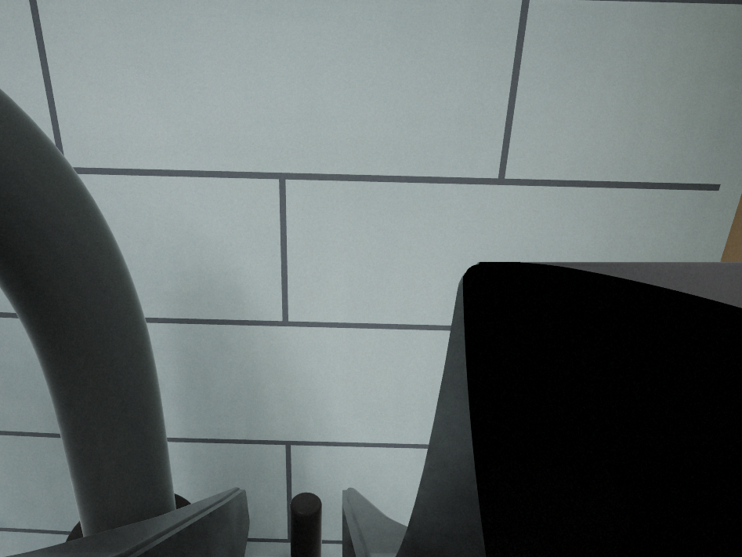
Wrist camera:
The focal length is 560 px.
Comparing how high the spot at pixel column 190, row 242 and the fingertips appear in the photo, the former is higher.
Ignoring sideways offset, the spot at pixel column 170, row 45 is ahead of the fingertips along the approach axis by 1.7 in.
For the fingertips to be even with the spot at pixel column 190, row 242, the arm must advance 1.5 in.
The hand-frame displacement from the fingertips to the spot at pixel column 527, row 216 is 2.1 in to the right, 2.0 in up and 1.5 in forward.
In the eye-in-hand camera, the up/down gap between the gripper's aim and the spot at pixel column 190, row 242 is 1.8 in up.
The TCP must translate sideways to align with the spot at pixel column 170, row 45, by 1.0 in to the left.
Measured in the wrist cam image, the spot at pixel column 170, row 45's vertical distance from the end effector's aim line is 3.4 in up.
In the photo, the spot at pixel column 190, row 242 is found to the left of the gripper.
